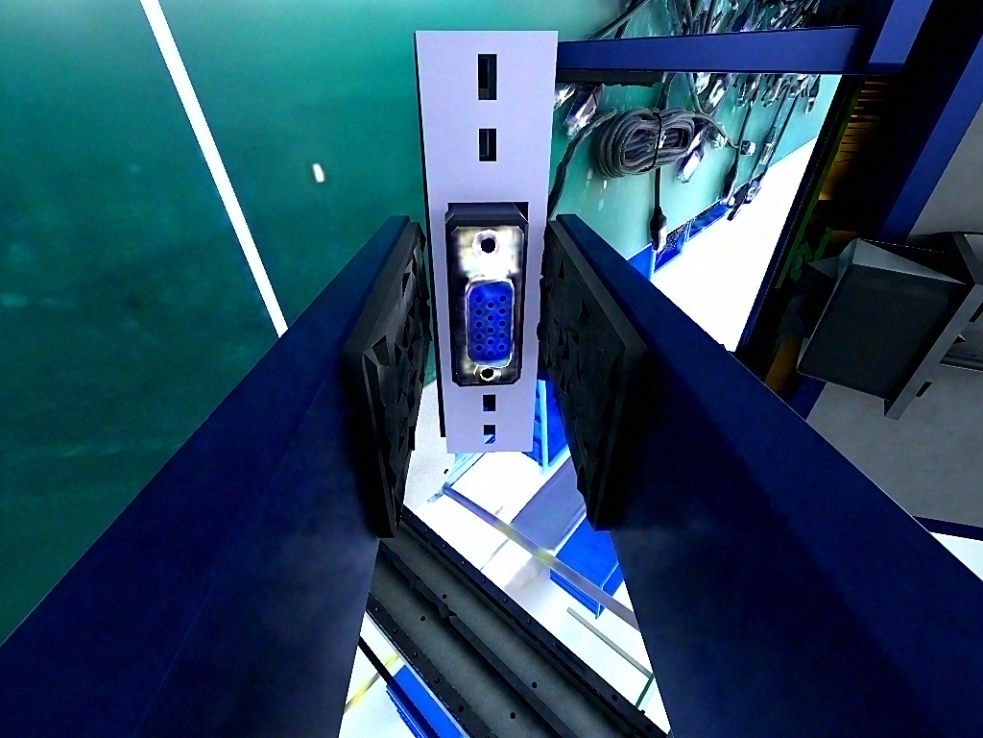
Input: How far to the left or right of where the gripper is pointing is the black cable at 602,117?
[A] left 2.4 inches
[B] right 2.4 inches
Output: [B]
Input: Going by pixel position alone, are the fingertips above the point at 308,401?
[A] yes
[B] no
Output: [A]
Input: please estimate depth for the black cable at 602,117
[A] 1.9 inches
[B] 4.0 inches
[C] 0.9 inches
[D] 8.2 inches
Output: [D]
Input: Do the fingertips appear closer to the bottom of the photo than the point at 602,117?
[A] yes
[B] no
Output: [A]
